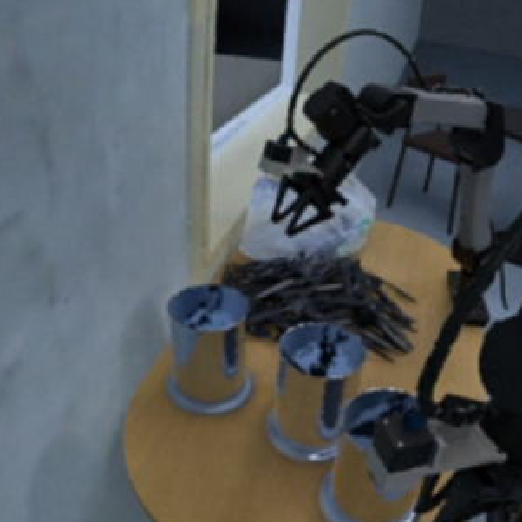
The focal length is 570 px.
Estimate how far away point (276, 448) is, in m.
0.85
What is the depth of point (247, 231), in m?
1.29
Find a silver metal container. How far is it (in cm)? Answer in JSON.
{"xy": [195, 382], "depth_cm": 88.3}
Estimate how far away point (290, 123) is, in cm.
78.8
